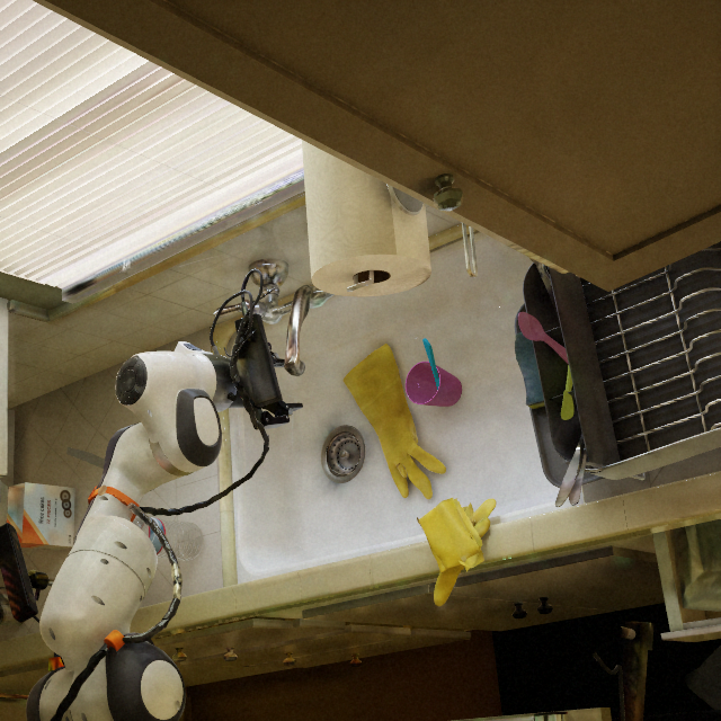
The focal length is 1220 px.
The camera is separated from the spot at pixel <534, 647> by 9.2 ft.
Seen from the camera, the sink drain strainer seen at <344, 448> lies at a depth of 7.7 ft.
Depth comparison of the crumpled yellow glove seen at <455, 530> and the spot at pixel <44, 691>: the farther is the crumpled yellow glove seen at <455, 530>.
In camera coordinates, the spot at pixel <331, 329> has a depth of 7.5 ft.
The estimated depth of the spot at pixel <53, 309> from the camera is 7.4 ft.
